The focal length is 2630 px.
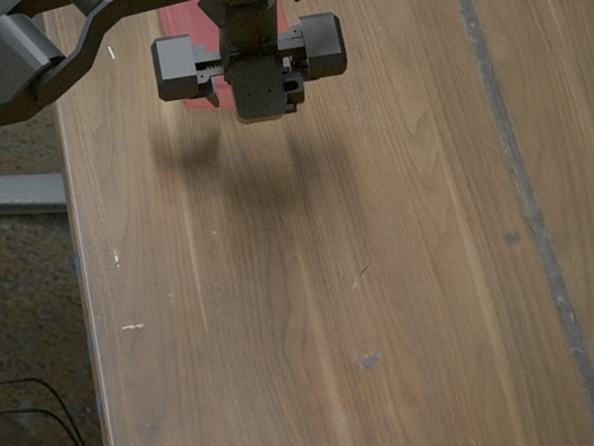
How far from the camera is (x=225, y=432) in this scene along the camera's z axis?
94.78 inches

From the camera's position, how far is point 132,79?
2.677 meters

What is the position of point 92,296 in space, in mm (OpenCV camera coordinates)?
(-193, 69, 2481)

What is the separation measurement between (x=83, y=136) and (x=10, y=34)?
1.169ft

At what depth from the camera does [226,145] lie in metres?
2.644

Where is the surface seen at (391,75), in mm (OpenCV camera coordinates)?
(100, -154, 2757)

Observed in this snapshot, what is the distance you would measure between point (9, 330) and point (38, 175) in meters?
0.259

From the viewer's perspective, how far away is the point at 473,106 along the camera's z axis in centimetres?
275.2

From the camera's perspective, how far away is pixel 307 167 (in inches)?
104.20

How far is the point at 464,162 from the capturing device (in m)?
2.695

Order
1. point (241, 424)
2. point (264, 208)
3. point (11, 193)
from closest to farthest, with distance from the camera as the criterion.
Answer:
point (241, 424)
point (264, 208)
point (11, 193)

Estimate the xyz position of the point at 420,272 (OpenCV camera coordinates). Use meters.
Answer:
(0.121, 0.048, 2.585)

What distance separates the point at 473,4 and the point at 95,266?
58.9 cm

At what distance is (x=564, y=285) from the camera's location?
261.1cm

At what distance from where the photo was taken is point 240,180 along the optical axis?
2.616m

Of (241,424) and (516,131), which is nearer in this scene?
(241,424)

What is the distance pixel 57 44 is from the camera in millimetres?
2689

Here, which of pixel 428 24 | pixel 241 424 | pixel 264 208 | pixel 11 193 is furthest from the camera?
pixel 11 193

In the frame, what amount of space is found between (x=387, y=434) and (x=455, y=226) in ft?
0.922

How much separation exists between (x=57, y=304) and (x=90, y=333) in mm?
1142

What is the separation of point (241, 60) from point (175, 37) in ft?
0.282

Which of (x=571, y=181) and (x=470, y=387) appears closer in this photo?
(x=470, y=387)
